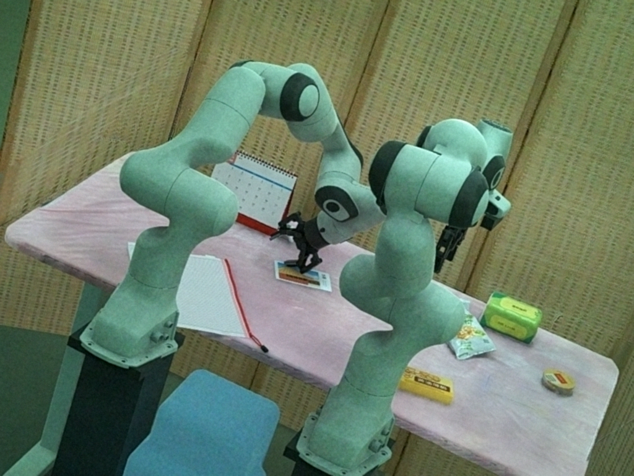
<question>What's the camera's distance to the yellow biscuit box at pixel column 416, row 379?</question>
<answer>About 3.31 m.</answer>
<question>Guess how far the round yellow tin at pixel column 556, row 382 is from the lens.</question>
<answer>About 3.51 m.</answer>
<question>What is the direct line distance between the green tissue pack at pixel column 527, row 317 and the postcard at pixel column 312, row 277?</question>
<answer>Around 0.54 m, point to point.</answer>
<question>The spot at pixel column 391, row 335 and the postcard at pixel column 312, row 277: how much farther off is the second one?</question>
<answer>Around 0.76 m, I think.</answer>
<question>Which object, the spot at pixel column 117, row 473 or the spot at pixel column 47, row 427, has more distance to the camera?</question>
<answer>I think the spot at pixel column 47, row 427.</answer>
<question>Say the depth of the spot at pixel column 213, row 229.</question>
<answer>I'd estimate 2.95 m.</answer>
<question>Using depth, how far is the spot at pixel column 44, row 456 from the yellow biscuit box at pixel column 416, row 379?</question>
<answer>Looks like 1.12 m.</answer>
